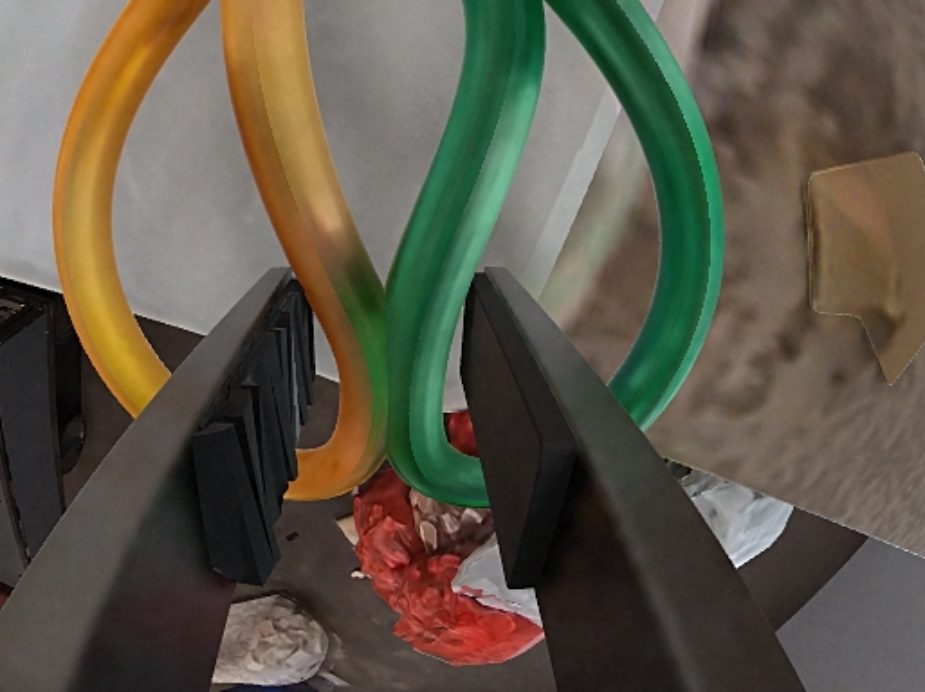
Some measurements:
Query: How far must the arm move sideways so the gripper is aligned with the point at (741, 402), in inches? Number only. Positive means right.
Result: 4.7
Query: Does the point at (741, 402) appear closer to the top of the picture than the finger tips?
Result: no
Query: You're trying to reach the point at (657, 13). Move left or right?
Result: right
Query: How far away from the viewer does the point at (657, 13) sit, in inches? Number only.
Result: 3.2
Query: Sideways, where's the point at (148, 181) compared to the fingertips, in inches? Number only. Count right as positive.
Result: -2.4
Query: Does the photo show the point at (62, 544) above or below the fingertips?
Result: below
